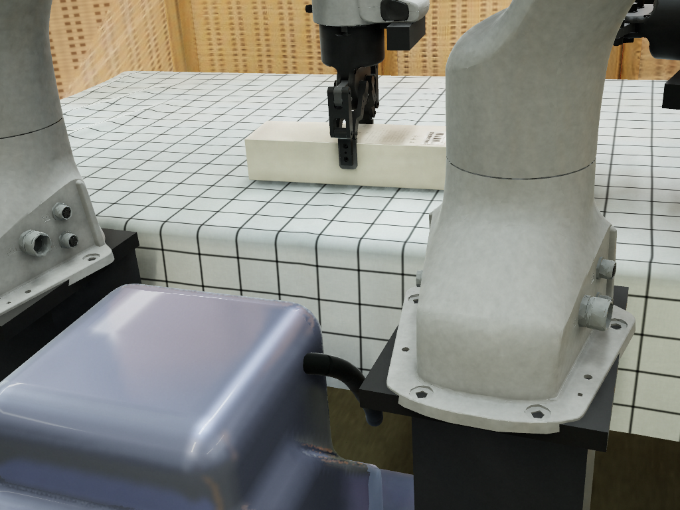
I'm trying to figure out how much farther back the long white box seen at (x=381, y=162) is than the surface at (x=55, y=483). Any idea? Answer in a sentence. The long white box seen at (x=381, y=162) is farther by 0.377 m.
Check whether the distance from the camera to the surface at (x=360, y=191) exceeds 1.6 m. no
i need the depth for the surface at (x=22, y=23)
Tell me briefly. Somewhere near 0.699 m.
